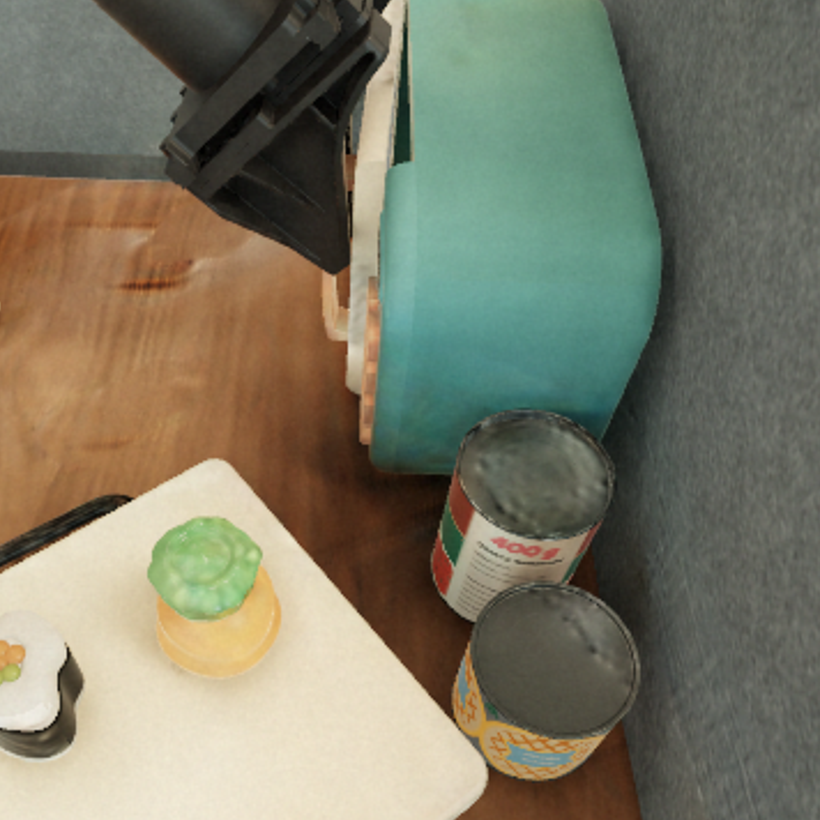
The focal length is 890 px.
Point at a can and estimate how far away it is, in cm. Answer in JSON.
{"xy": [540, 703], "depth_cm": 32.5}
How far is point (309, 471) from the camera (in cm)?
44.3
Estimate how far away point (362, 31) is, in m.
0.31
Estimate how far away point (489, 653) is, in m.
0.34
